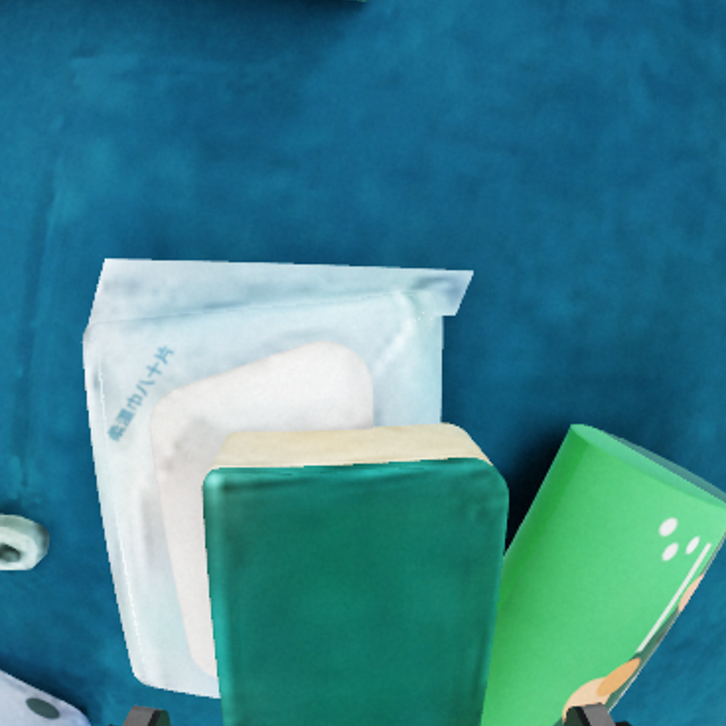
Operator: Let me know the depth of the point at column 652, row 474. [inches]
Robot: Its depth is about 6.5 in.
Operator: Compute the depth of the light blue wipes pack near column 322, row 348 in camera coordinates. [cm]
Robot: It's roughly 16.8 cm from the lens.
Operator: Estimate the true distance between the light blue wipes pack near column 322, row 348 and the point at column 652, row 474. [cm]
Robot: Just about 10.5 cm.
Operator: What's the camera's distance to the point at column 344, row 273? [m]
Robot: 0.177 m, roughly.
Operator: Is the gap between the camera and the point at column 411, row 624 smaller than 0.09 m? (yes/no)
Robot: no
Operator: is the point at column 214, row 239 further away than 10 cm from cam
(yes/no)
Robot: yes
